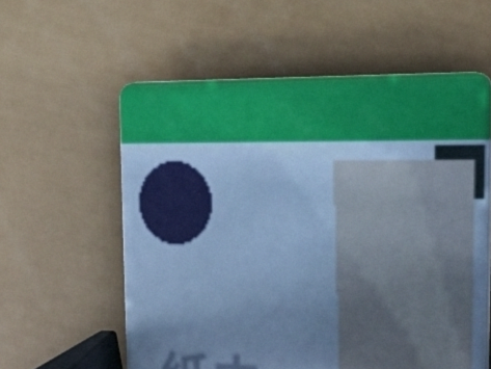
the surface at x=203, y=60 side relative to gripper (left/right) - Left.
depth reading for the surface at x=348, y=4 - 12.3 cm.
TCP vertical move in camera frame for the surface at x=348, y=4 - Up.
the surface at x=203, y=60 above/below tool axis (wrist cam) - Up by 5.2 cm.
